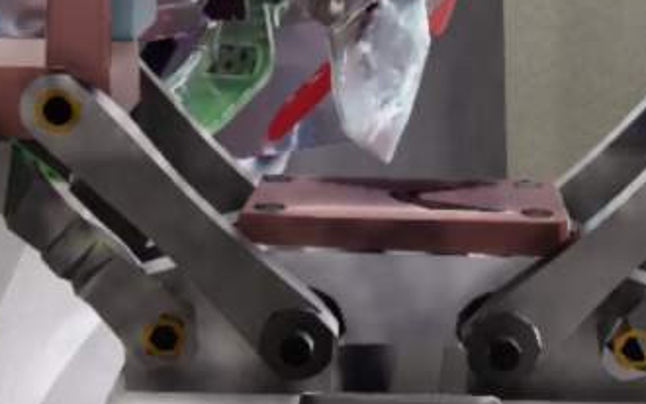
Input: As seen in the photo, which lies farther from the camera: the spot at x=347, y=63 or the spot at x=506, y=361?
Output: Farther: the spot at x=347, y=63
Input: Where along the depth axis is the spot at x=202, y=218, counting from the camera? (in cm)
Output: Estimated at 20 centimetres.
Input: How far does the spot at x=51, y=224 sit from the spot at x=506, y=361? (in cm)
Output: Estimated: 6 centimetres.
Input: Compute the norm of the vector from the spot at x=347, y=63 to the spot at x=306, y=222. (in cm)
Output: Approximately 53 centimetres.
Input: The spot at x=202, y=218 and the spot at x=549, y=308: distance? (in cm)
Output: It's about 5 centimetres.
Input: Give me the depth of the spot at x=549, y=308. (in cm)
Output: Close to 20 centimetres.
